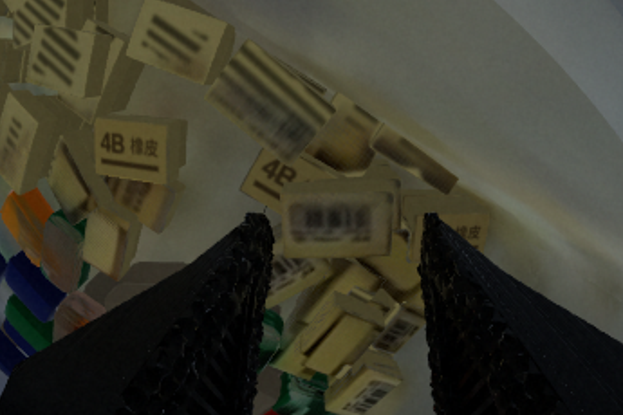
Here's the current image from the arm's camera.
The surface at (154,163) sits 68 mm from the gripper's fingertips.
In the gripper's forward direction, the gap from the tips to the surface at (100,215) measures 9 mm.
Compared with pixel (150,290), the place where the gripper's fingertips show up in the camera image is higher.
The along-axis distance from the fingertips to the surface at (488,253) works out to 9 mm.
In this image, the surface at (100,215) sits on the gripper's left.
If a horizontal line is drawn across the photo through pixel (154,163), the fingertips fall below it.
